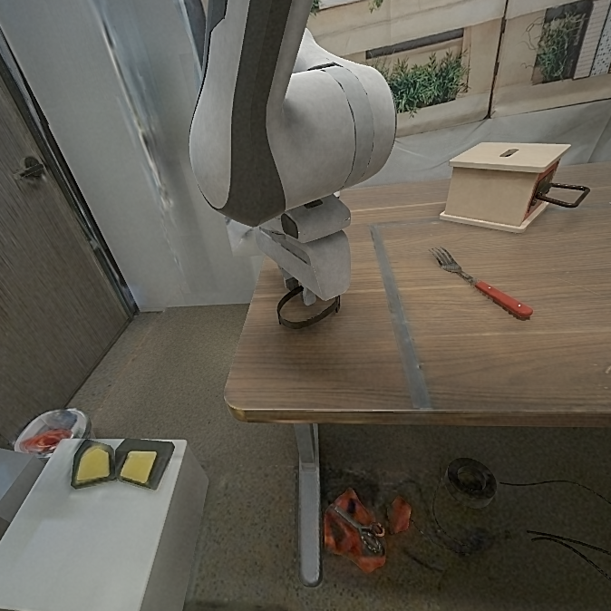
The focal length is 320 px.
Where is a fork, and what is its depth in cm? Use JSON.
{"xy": [498, 296], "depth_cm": 42.3}
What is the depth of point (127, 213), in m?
1.767
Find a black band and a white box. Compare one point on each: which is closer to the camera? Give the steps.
Black band: pixel (308, 323), depth ≈ 43.0 cm
White box: pixel (52, 558), depth ≈ 80.5 cm
Compare the depths: 43.0 < 80.5
Closer: black band
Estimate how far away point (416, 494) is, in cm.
105.8
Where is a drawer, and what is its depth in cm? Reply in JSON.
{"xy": [539, 188], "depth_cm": 55.3}
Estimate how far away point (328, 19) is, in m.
0.678
